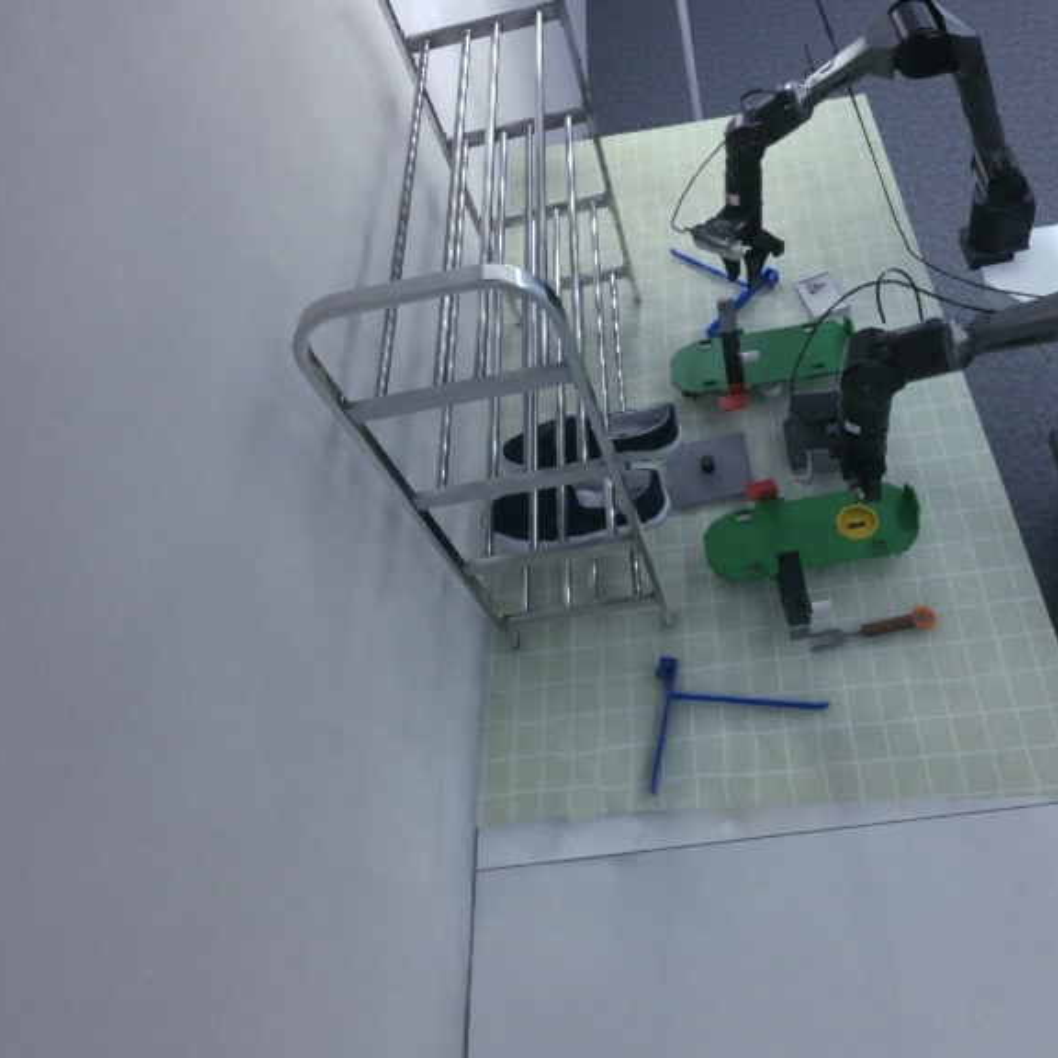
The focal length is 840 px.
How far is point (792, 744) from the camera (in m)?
1.03
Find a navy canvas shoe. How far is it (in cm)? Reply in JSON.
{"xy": [636, 443], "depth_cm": 116.5}
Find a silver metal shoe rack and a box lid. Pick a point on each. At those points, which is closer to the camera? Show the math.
Silver metal shoe rack: pixel (449, 281), depth ≈ 64.3 cm
Box lid: pixel (711, 472), depth ≈ 125.0 cm
Compare the depths: 64.3 < 125.0
Closer to the camera: silver metal shoe rack
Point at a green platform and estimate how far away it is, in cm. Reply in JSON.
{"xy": [691, 364], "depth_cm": 132.4}
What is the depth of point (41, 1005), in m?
0.44
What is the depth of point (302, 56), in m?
0.89
